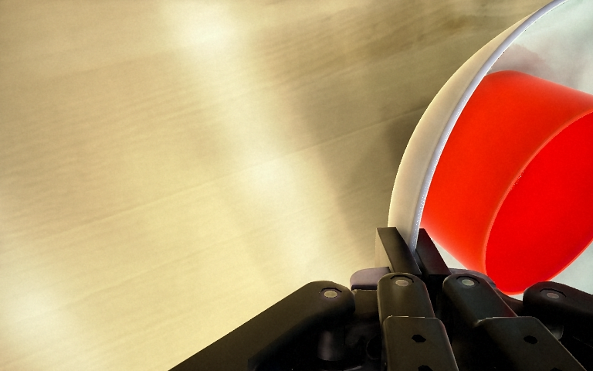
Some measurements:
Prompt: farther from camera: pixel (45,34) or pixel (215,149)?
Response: Pixel (215,149).

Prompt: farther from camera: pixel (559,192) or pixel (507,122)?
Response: Pixel (559,192).

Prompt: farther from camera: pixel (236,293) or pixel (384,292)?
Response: Pixel (236,293).

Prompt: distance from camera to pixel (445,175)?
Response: About 0.191 m.

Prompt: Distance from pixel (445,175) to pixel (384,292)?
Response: About 0.089 m.

